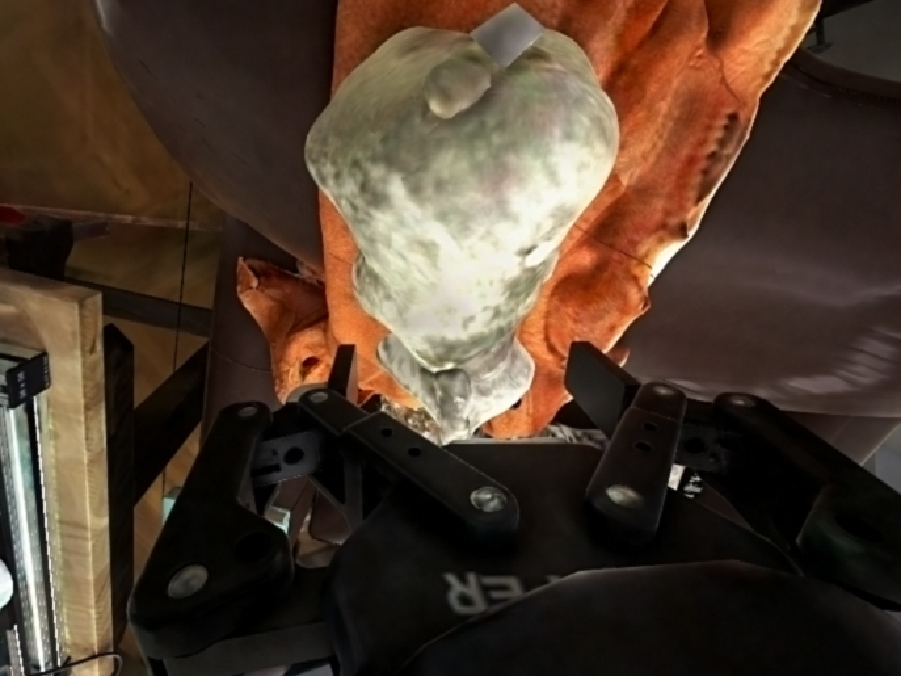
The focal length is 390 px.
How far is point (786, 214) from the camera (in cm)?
21.9
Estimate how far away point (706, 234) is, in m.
0.222
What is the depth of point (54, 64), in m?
0.911
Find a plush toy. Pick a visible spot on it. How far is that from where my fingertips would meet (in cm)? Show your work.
Where the fingertips would meet: at (459, 351), depth ≈ 17.2 cm
Plush toy: at (474, 151), depth ≈ 10.4 cm
Ahead = object depth - fingertip depth = 10.4 - 17.2 = -6.8 cm
Right of the fingertips ≈ -0.5 cm
Down from the fingertips ≈ -5.8 cm
Total distance = √(ahead² + right² + down²) = √((-6.8)² + (-0.5)² + (-5.8)²) = 9.0 cm
